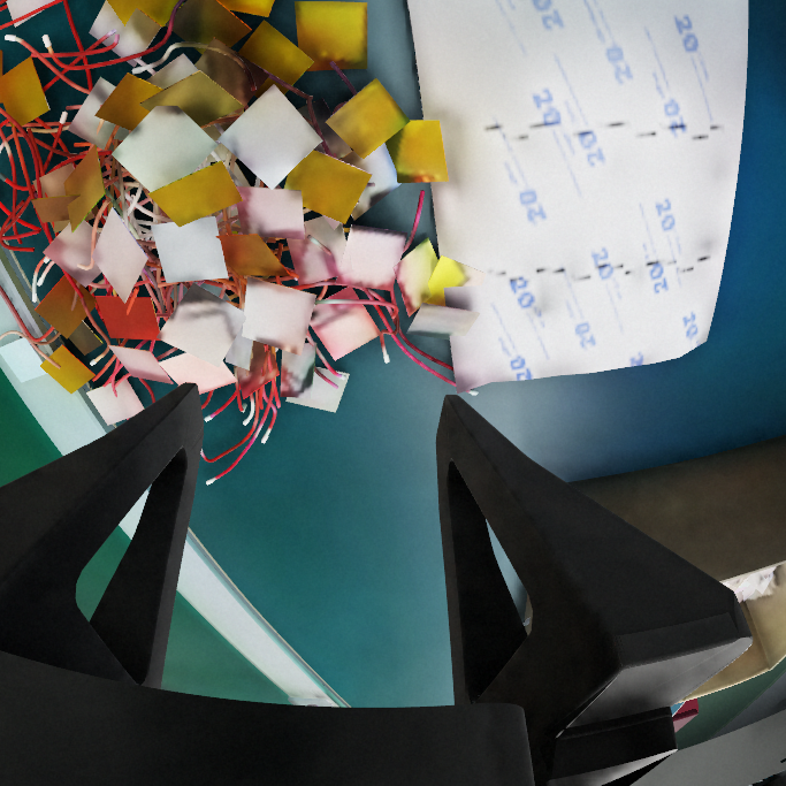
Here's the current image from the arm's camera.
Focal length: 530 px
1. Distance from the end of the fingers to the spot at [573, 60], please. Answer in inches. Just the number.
5.2
